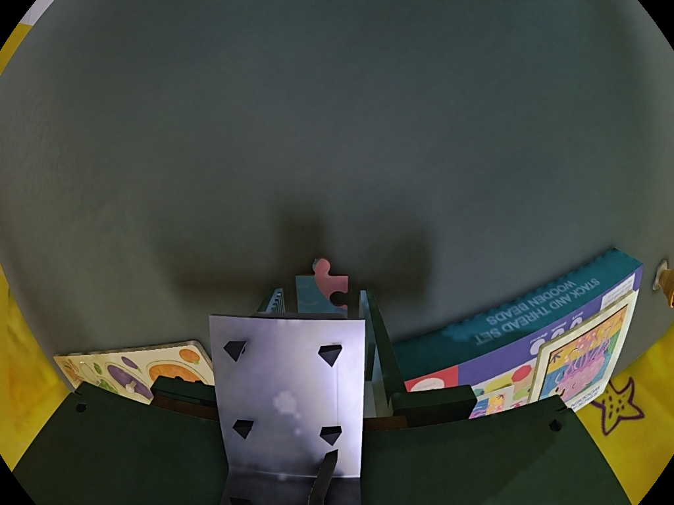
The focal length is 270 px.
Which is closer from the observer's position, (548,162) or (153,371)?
(548,162)

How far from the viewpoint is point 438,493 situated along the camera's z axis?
0.037 metres

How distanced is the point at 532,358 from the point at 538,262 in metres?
0.066

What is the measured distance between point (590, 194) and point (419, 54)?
0.156 meters

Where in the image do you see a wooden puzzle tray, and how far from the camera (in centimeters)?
(600, 316), 12.2 centimeters

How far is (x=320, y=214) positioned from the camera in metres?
0.143

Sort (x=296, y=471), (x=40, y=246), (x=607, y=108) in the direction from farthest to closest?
(x=40, y=246) > (x=607, y=108) > (x=296, y=471)

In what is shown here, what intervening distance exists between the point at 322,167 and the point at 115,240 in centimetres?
15.7

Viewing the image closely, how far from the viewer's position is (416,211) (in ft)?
0.466

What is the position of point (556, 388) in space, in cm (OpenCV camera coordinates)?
(17.7, 11.0, 14.8)

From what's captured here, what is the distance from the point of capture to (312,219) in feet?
0.474

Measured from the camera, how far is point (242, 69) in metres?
0.115

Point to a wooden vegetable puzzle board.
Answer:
[95,362]

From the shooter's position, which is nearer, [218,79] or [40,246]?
[218,79]

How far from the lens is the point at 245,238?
148 millimetres

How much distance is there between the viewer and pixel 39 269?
161 millimetres

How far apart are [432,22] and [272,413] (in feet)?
0.587

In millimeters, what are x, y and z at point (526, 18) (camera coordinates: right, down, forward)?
(120, -149, 94)

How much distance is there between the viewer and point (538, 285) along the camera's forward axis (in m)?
0.158
